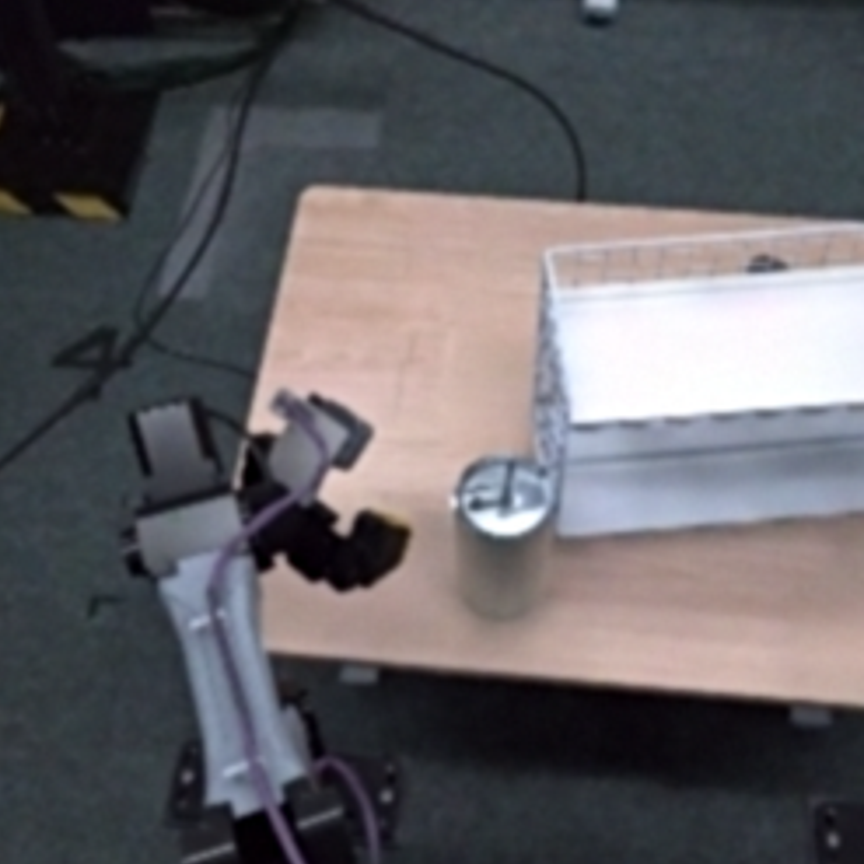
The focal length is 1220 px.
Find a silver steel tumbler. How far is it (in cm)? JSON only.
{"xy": [515, 578], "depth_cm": 108.4}
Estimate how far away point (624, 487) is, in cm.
121.7
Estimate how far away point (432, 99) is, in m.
2.480
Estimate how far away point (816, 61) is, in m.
2.526
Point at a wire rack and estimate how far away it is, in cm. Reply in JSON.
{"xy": [557, 372], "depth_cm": 107.3}
